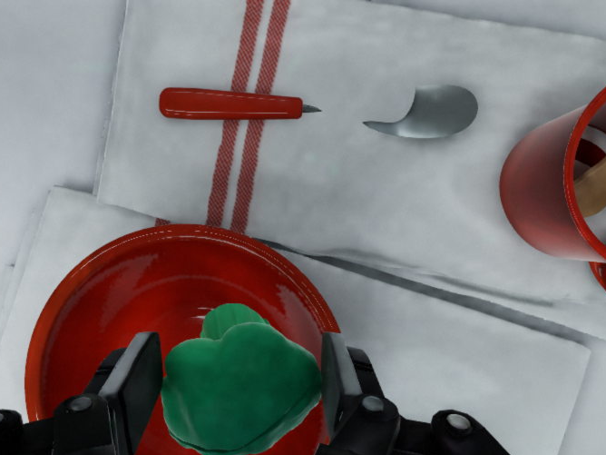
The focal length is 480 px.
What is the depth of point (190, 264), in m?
0.258
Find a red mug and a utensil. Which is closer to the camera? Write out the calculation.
Red mug: pixel (542, 205), depth ≈ 23.1 cm
Utensil: pixel (242, 105), depth ≈ 27.3 cm
Depths: 23.1 < 27.3
Answer: red mug
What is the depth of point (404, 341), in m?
0.279
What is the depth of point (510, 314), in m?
0.287
